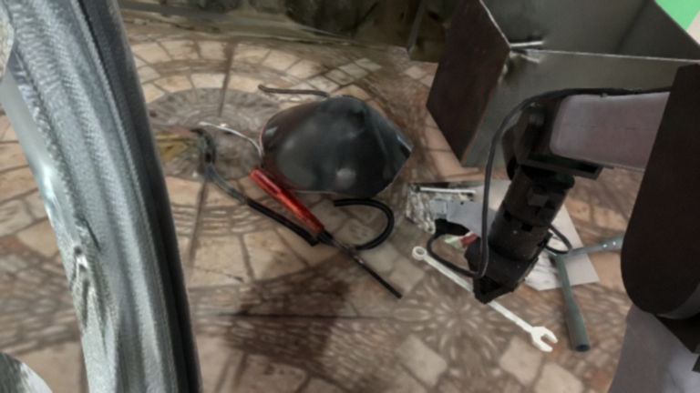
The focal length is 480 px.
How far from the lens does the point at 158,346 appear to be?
13.84 inches

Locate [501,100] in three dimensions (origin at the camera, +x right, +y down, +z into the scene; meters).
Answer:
(0.256, -0.163, 0.811)

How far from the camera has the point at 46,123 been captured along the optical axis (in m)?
0.266

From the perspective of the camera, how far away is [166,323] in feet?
1.192

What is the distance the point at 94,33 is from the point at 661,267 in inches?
13.05

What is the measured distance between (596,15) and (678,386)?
0.956m

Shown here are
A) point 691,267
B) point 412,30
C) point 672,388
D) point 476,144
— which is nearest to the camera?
point 691,267

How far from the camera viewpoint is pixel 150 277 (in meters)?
0.349

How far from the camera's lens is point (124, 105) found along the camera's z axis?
32.1 centimetres

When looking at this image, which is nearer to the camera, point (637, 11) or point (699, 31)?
point (637, 11)

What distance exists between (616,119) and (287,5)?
0.993 m

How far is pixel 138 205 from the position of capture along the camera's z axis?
0.339 m

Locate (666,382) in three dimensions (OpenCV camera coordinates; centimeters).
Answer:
(15.4, 9.1, 23.4)

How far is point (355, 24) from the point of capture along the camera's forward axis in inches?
48.37

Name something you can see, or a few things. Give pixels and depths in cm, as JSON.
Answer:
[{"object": "black headlight", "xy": [334, 125], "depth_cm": 69.2}, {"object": "silver wrench", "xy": [549, 334], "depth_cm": 58.9}, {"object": "red handled screwdriver", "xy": [279, 191], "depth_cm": 73.2}]

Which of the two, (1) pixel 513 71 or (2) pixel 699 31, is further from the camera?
(2) pixel 699 31

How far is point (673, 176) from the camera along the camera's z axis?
9.22 inches

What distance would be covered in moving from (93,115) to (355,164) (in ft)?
1.445
